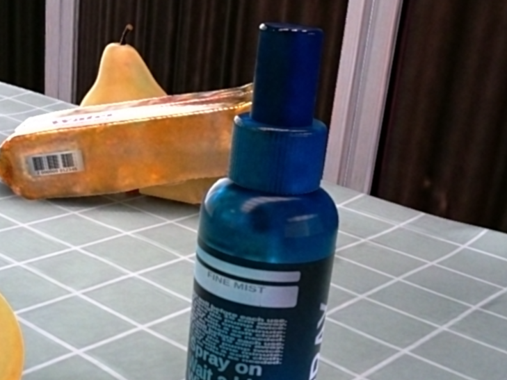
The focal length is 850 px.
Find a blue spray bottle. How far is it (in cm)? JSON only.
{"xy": [242, 317], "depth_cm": 23.9}
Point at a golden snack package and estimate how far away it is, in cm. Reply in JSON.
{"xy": [50, 167], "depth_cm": 52.9}
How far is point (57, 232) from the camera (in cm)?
49.3
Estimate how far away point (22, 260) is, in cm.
44.9
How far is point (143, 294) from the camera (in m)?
0.42
